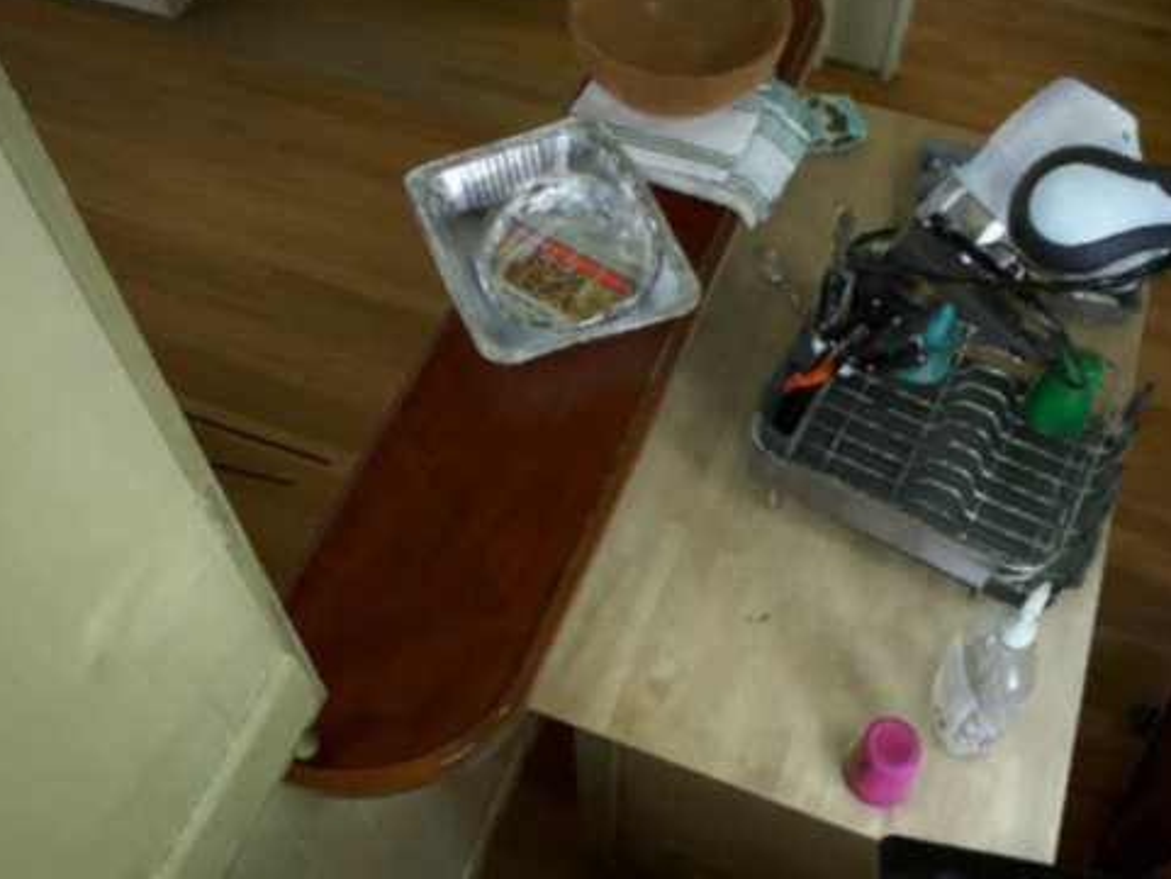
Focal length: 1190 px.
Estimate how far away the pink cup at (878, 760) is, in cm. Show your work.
Real span ≈ 8.0 cm
Edges: (845, 749), (917, 773)
Apparent span = sqrt((917 - 845)^2 + (773 - 749)^2) = 76 px
Distance from the camera = focal length * real span / apparent span = 1190 * 8.0 / 76 = 125.3 cm
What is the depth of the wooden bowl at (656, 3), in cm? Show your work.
Real span ≈ 27.7 cm
Edges: (572, 30), (788, 30)
Apparent span = 788 - 572 = 216 px
Distance from the camera = focal length * real span / apparent span = 1190 * 27.7 / 216 = 152.6 cm
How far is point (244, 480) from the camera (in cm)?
247.3
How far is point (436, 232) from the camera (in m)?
1.359
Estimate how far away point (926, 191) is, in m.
1.687
